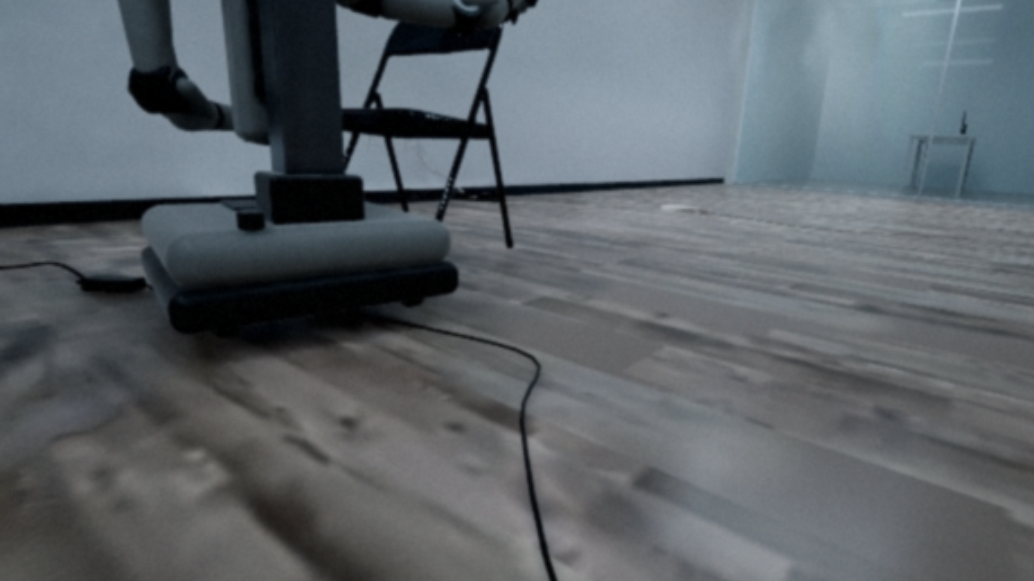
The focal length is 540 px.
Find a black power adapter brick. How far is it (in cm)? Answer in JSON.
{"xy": [119, 285], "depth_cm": 118.6}
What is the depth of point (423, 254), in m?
1.049
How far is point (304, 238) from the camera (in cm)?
90.4
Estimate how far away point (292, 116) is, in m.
0.920
